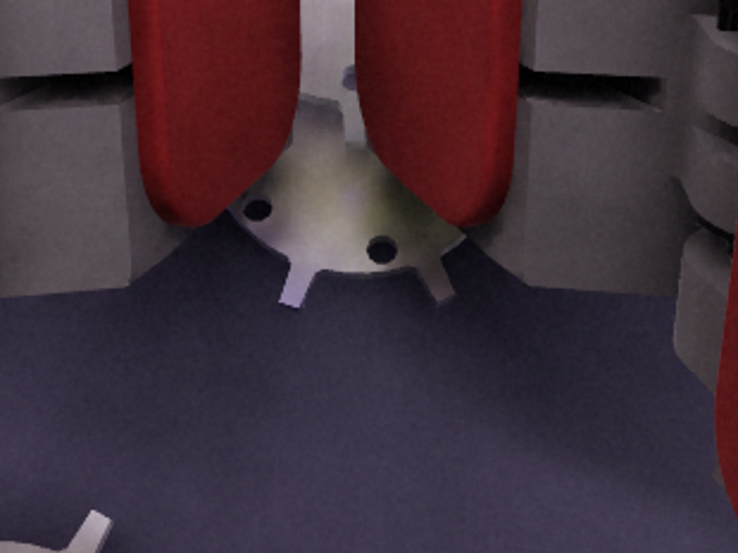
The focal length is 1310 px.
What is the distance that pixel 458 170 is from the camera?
0.11 meters

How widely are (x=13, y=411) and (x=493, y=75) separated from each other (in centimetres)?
6.8

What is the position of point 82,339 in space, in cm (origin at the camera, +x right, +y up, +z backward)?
(-3.1, -0.7, -14.2)

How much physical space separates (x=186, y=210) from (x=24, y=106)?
0.054ft

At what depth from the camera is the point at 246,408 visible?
0.458 ft

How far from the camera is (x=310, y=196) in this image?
0.14 m

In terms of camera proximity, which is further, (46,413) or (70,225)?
(46,413)

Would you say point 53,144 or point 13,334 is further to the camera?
point 13,334

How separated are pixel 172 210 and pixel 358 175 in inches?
1.62

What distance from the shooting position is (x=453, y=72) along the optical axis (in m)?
0.11

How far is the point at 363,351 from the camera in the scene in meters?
0.14

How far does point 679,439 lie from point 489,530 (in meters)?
0.02

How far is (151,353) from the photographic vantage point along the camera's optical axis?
14.1cm

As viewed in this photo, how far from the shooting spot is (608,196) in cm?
10.3

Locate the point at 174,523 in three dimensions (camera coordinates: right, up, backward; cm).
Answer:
(-2.0, -2.5, -13.5)

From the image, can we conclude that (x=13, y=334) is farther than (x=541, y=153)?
Yes

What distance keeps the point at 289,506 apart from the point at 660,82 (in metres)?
0.06

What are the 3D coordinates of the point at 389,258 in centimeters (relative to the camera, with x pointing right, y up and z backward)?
(0.2, 0.2, -14.5)

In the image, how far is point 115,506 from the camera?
13.6 cm

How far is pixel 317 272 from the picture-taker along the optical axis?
5.62 inches
